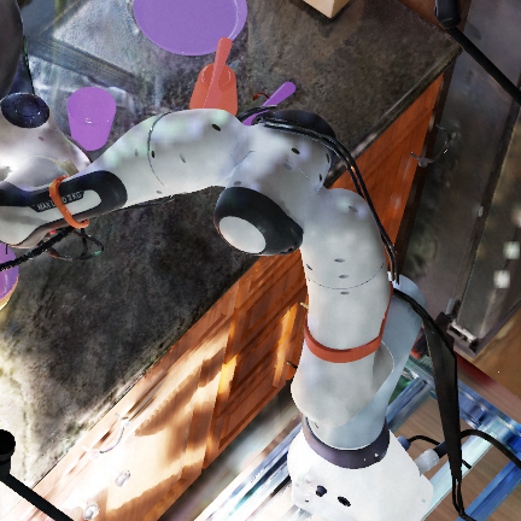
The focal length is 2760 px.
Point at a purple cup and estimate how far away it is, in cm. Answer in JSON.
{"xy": [95, 116], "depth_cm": 437.0}
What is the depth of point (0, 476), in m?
3.640
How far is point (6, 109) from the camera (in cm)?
387.9
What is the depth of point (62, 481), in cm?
424.6
